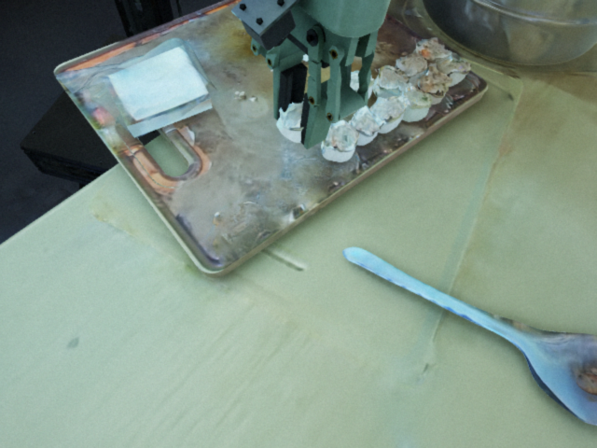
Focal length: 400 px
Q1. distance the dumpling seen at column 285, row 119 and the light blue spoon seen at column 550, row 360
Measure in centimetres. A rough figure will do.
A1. Looks like 28 centimeters.

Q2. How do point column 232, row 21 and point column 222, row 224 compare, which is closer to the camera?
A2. point column 222, row 224

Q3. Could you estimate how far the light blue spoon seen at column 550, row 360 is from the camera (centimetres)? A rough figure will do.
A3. I'd estimate 31 centimeters.

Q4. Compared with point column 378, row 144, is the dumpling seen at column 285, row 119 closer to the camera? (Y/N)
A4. Y

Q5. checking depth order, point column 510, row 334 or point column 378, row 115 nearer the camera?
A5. Point column 510, row 334 is closer.

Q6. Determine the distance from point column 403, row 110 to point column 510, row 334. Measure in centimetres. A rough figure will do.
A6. Approximately 22 centimeters.

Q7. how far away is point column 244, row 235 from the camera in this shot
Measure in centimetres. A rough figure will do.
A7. Maybe 33 centimeters.

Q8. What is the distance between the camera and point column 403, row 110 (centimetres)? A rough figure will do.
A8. Approximately 39 centimeters.

